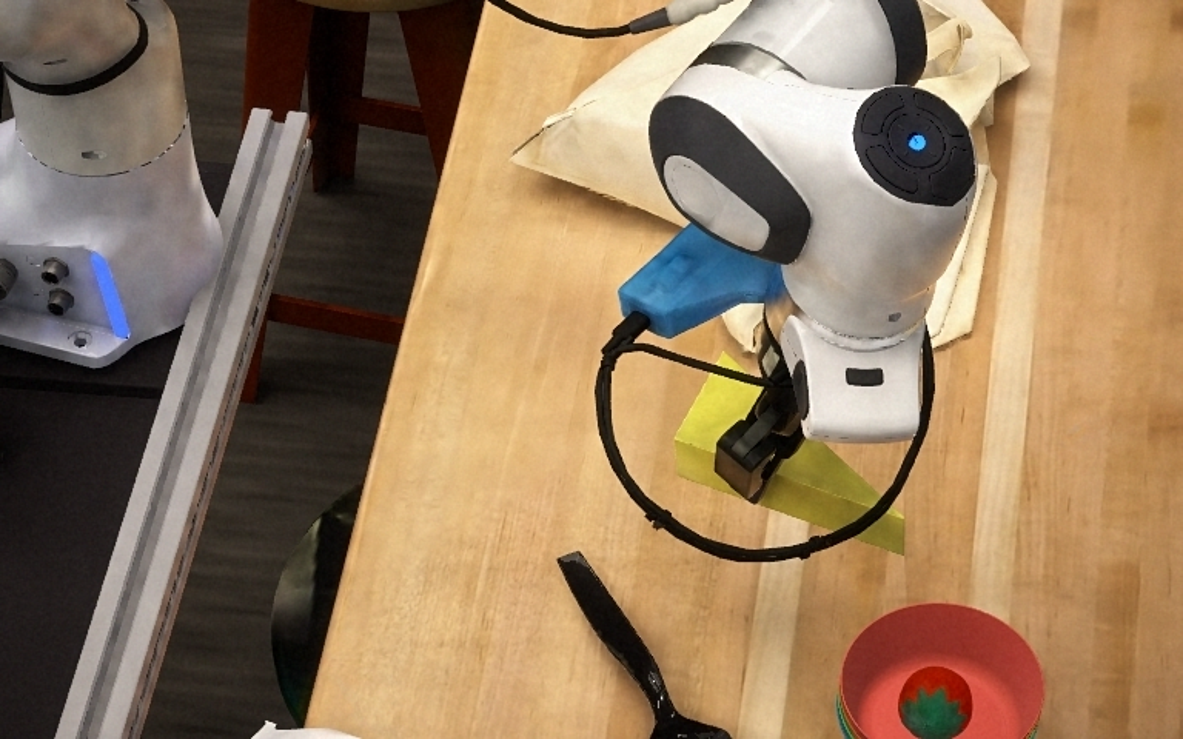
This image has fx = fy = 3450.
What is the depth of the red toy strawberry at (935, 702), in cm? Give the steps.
Actual span ≈ 4.3 cm
Endpoints: (898, 702), (971, 702)
Apparent span = 971 - 898 = 73 px
Depth = focal length * actual span / apparent span = 3450 * 4.3 / 73 = 203.2 cm
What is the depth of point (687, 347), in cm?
230.2
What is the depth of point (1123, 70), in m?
2.470
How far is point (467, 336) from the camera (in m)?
2.313
